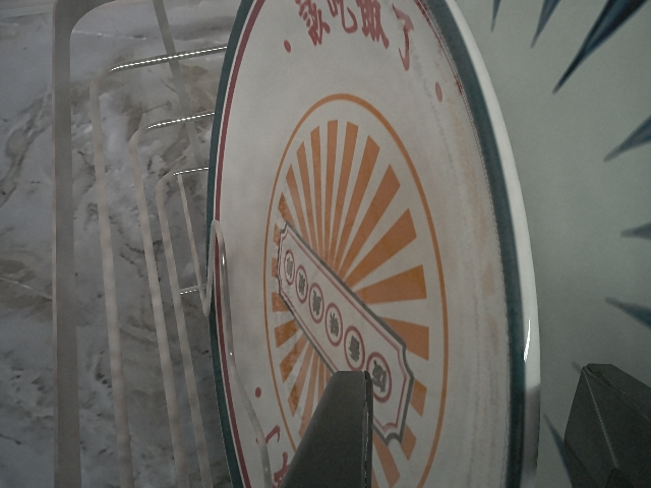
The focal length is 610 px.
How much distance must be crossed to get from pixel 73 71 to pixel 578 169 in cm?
31.7

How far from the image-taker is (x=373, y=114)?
0.14m

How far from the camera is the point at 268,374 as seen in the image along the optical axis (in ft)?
0.71

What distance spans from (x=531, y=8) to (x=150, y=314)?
19.9cm

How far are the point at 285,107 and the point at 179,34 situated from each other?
218 millimetres

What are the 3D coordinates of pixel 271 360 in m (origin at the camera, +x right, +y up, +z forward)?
(-0.019, -0.041, 0.214)

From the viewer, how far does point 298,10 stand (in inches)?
6.36

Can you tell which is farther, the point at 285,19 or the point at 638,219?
the point at 285,19

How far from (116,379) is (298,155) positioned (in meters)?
0.08

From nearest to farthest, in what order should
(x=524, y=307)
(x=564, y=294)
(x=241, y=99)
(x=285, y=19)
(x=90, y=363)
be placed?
(x=524, y=307) → (x=564, y=294) → (x=285, y=19) → (x=241, y=99) → (x=90, y=363)

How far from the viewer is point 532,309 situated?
75mm

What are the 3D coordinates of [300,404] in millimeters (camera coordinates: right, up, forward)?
(-8, -50, 191)

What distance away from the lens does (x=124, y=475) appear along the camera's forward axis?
0.486 feet

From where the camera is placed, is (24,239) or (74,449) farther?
(24,239)

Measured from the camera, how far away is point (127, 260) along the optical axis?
0.921 feet

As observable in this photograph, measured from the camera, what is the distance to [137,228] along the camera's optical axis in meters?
0.29

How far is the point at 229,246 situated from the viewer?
232 mm

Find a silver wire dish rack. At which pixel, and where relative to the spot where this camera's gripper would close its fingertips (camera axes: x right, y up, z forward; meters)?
(155,288), offset (-0.078, 0.007, 0.128)
